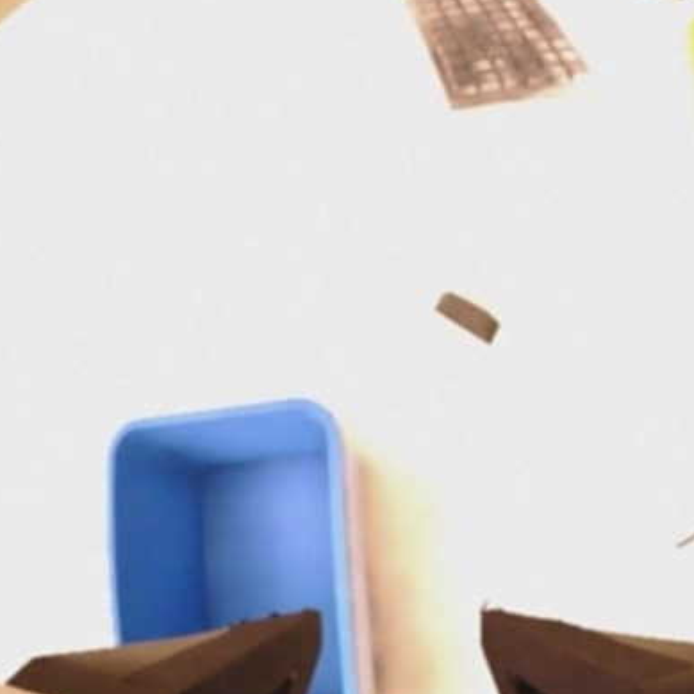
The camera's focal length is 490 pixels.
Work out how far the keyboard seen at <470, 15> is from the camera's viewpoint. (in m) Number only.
0.377
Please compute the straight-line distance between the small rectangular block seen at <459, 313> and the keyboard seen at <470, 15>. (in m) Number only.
0.310
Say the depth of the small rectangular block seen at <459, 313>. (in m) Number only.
0.277
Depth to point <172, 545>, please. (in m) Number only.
0.254
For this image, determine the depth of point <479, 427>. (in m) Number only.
0.266
